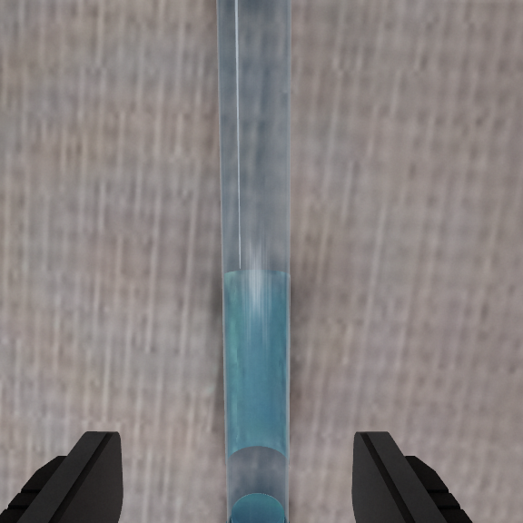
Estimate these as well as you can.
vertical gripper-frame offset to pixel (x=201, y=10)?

up: 14.0cm

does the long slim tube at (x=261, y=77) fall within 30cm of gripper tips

yes

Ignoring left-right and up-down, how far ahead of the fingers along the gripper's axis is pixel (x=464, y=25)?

approx. 9.1cm

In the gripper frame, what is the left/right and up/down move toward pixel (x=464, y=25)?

right: 9.1cm / up: 13.5cm

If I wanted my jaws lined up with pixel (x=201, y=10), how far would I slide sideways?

left: 1.7cm

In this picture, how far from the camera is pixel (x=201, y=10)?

approx. 16.1cm

